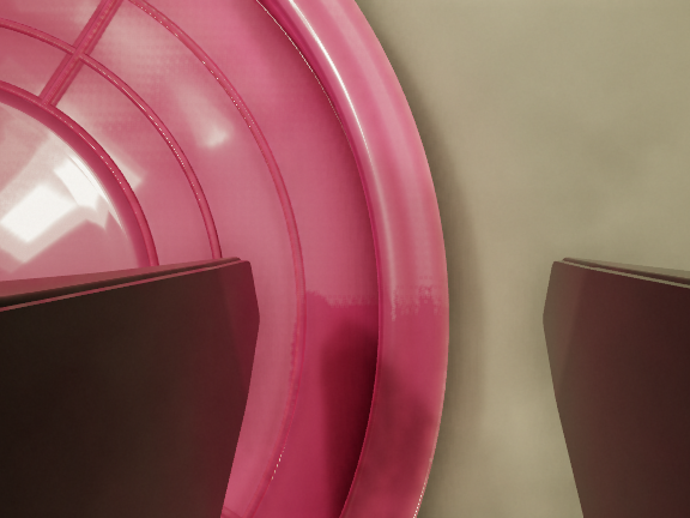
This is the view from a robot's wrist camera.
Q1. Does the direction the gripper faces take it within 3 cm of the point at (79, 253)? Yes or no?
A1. No.

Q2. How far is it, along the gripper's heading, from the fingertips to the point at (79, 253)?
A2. 2.2 cm.

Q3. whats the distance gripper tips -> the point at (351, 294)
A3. 2.6 cm.

